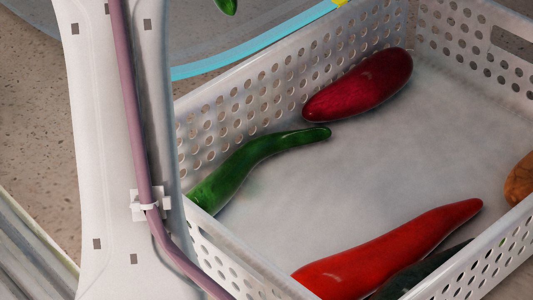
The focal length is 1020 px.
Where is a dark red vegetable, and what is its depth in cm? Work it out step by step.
Pixel: (379, 84)
Edges: (347, 71), (371, 108)
Apparent span = √((371 − 347)² + (108 − 71)²) = 44 px
Actual span ≈ 3.7 cm
Depth = focal length × actual span / apparent span = 1020 × 3.7 / 44 = 85.8 cm
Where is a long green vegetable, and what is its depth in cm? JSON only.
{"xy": [267, 145], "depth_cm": 81.6}
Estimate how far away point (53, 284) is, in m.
0.77
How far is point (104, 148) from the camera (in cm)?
47.5
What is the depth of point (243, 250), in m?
0.64
